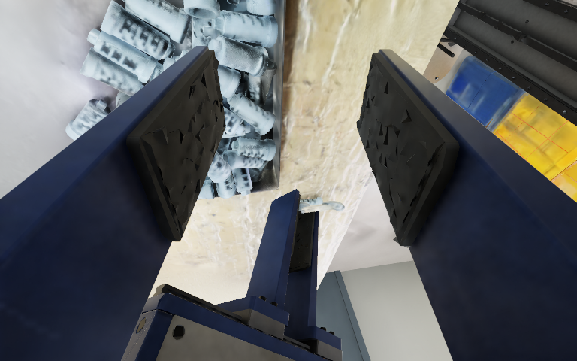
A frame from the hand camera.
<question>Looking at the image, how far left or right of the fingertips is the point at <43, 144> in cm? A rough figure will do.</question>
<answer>18 cm left</answer>
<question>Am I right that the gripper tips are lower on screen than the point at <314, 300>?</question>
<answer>no</answer>
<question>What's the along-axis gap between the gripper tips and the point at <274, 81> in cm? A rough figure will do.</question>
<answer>~11 cm</answer>
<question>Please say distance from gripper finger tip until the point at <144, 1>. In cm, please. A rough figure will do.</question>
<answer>~11 cm</answer>
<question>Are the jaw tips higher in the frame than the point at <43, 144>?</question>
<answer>yes</answer>
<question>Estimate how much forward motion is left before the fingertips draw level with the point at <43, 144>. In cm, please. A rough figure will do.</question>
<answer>~8 cm</answer>
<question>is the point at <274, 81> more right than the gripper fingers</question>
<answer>no</answer>
